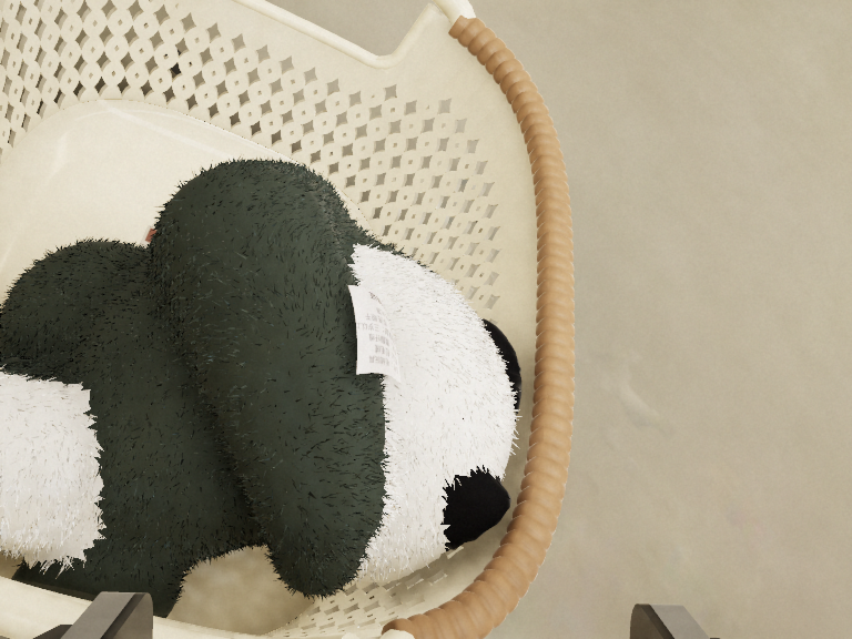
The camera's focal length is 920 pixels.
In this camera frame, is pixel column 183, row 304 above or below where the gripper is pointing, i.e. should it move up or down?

up

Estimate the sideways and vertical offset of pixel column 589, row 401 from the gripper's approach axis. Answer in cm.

10.3 cm right, then 1.8 cm down

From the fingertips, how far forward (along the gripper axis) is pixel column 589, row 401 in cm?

33.9 cm

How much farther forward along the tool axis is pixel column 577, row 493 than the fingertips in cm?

30.0 cm

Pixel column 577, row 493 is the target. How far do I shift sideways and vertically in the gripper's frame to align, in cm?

8.9 cm right, then 5.7 cm down

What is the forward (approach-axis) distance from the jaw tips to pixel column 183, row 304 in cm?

11.5 cm

